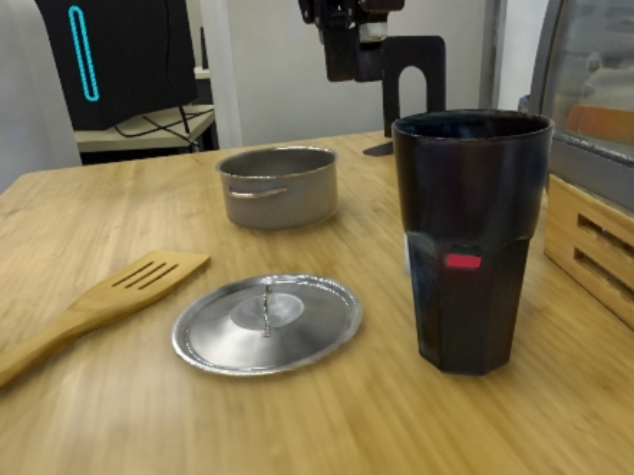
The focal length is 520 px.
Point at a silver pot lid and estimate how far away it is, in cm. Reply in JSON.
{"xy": [238, 335], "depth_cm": 31.3}
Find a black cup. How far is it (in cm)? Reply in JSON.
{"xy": [456, 158], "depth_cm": 22.4}
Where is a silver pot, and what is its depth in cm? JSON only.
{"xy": [294, 201], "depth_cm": 47.5}
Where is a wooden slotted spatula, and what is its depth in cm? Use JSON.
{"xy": [108, 297], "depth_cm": 36.4}
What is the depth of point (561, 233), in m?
0.384
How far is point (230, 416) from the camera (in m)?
0.260
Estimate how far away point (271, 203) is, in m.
0.471
